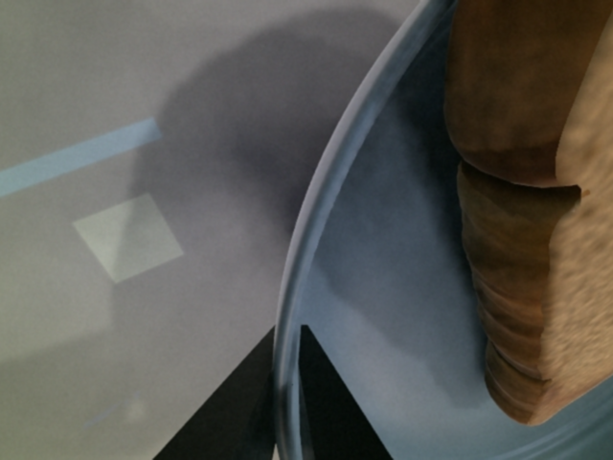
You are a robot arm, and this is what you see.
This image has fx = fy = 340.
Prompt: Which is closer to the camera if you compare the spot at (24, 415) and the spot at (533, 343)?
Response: spot at (533, 343)

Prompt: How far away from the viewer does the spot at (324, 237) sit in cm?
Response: 8.2

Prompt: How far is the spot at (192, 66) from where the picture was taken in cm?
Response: 10.5

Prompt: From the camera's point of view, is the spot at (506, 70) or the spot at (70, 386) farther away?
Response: spot at (70, 386)

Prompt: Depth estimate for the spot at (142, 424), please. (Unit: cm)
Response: 14.7

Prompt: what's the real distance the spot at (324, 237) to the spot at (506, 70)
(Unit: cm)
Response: 5.2

